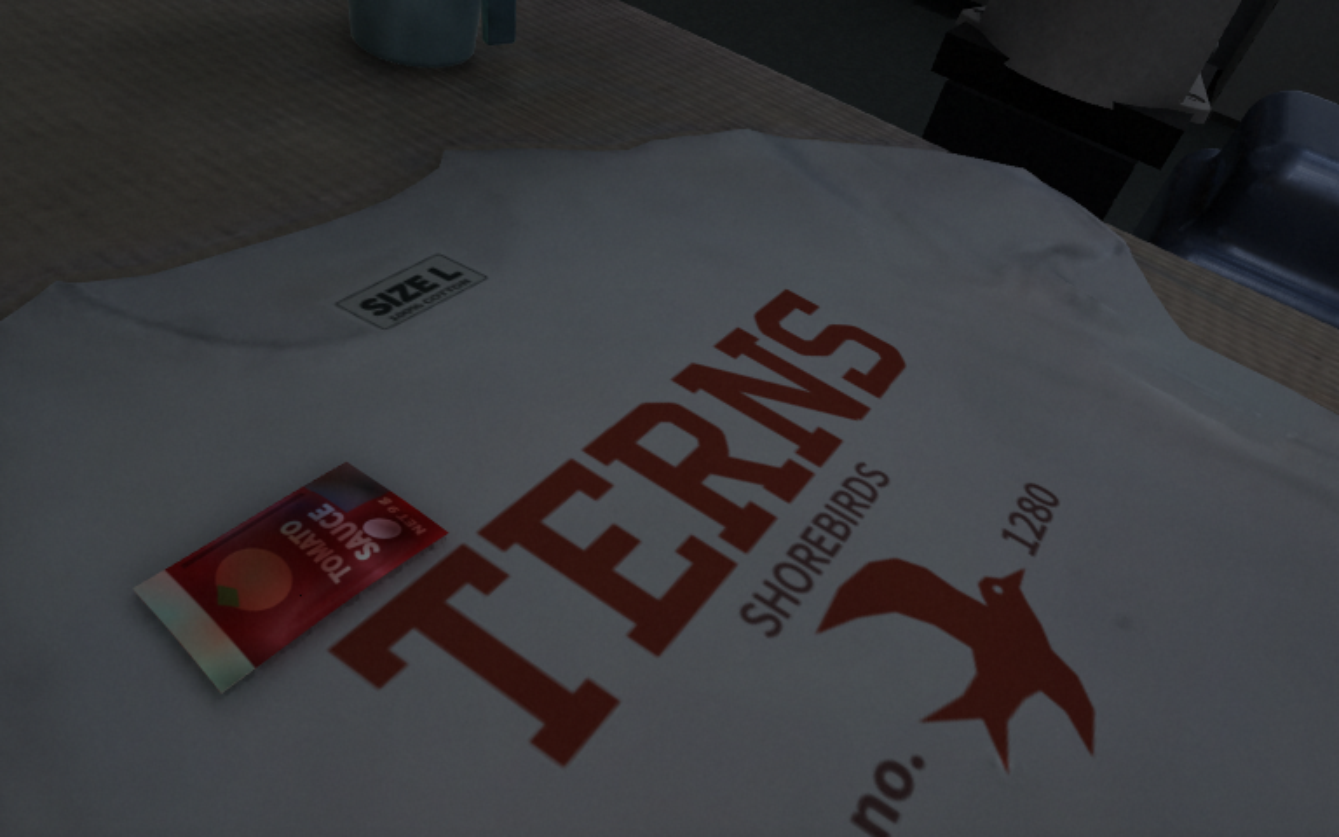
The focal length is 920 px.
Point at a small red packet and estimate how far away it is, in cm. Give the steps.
Position in the image: (307, 537)
Endpoints: (177, 640), (390, 490)
Span in the image = sqrt((390 - 177)^2 + (640 - 490)^2) = 261 px
True span: about 6.5 cm
Distance = focal length * true span / span in the image = 920 * 6.5 / 261 = 22.9 cm
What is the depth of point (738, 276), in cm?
38.8
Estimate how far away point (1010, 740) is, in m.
0.25
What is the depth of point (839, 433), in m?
0.33
